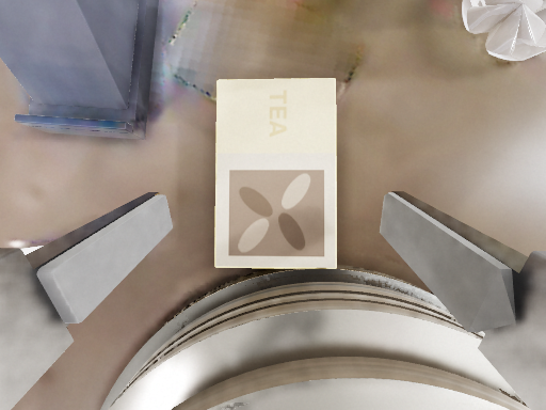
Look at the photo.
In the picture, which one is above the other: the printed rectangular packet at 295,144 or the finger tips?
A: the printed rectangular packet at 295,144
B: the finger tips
A
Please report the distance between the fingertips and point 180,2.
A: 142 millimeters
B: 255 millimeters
A
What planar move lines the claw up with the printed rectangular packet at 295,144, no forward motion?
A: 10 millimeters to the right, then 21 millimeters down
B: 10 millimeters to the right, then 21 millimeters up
B
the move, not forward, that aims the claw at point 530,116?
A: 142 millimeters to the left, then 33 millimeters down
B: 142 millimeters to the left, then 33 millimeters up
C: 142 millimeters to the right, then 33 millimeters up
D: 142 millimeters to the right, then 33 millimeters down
C
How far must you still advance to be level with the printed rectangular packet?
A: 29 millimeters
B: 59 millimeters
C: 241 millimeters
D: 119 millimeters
A
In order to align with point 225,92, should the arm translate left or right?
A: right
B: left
B
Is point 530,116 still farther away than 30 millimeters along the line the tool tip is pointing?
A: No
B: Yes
B
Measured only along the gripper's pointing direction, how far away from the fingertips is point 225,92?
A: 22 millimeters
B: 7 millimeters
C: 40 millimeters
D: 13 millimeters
C
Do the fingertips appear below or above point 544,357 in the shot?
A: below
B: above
B
